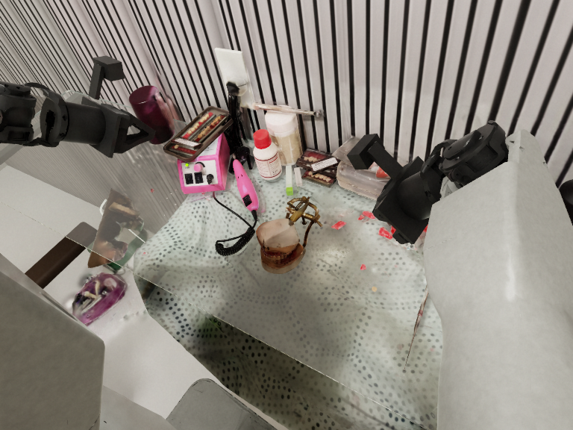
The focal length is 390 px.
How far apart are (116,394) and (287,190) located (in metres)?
0.421

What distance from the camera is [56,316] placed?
24.1cm

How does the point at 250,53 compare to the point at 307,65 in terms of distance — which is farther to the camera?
the point at 250,53

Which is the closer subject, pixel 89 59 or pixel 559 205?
pixel 559 205

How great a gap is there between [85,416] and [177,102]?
74.0 centimetres

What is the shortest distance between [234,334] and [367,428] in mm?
243

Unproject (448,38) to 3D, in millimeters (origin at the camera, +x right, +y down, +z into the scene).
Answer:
(207, -225, 495)

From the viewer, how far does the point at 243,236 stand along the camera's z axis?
66.5 cm

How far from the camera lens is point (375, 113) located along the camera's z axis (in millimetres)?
635

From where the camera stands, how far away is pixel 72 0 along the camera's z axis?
830mm

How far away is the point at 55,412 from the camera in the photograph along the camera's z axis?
0.870 feet

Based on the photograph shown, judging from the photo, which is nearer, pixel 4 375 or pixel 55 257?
pixel 4 375

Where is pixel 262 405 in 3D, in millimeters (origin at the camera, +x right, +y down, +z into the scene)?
(-36, 294, 598)

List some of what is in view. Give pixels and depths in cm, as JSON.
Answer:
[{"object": "dental model", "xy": [284, 242], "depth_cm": 57.7}, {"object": "pink drill control box", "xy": [201, 171], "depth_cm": 74.5}, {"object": "purple bag", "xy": [106, 294], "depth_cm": 152.2}, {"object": "tooth card", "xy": [213, 125], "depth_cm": 78.3}]

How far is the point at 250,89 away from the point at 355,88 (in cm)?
21.7

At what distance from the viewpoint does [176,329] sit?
25.38 inches

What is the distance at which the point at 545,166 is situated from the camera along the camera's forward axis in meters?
0.353

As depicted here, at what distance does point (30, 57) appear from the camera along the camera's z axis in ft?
3.649
